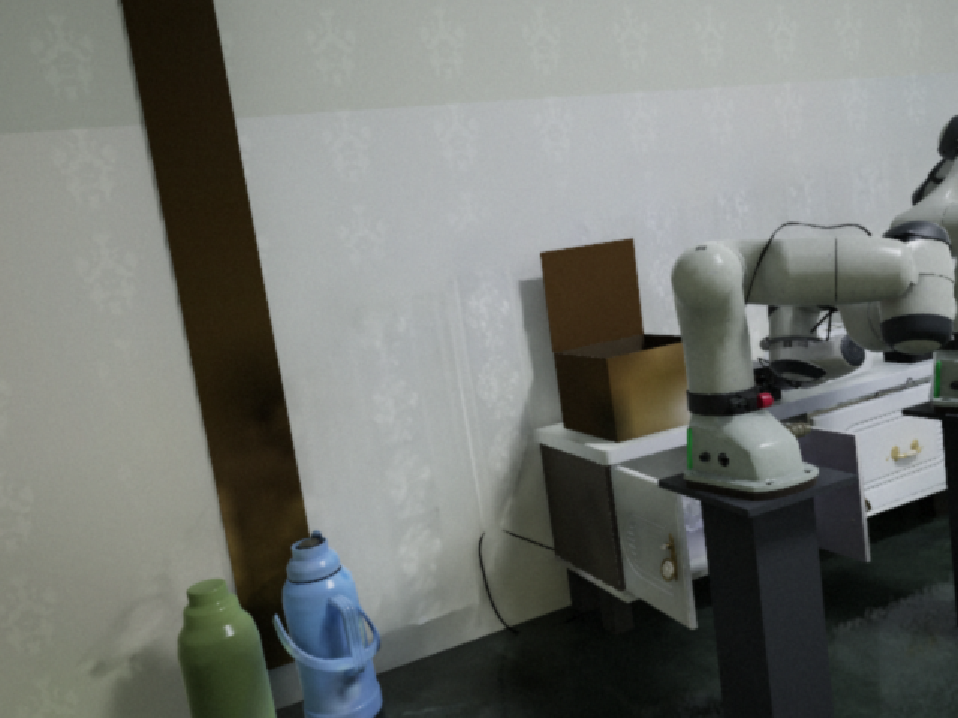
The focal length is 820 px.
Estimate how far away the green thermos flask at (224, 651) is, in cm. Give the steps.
True size ≈ 15.3 cm
Edges: (178, 661), (261, 644)
Size in pixels = √((261 - 178)² + (661 - 644)²) = 85 px
Depth = focal length · true size / size in pixels = 820 · 15.3 / 85 = 147.6 cm
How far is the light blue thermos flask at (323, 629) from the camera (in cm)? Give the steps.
True size ≈ 17.5 cm
Edges: (282, 644), (367, 615)
Size in pixels = √((367 - 282)² + (644 - 615)²) = 90 px
Depth = focal length · true size / size in pixels = 820 · 17.5 / 90 = 159.4 cm
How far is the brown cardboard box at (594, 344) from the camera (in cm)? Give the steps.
True size ≈ 27.7 cm
Edges: (552, 351), (662, 335)
Size in pixels = √((662 - 552)² + (351 - 335)²) = 111 px
Depth = focal length · true size / size in pixels = 820 · 27.7 / 111 = 204.6 cm
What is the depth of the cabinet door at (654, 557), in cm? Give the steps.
True size ≈ 28.7 cm
Edges: (644, 474), (662, 611)
Size in pixels = √((662 - 644)² + (611 - 474)²) = 138 px
Depth = focal length · true size / size in pixels = 820 · 28.7 / 138 = 170.5 cm
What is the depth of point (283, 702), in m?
1.812
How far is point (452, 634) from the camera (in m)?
1.974
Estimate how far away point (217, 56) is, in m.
1.683
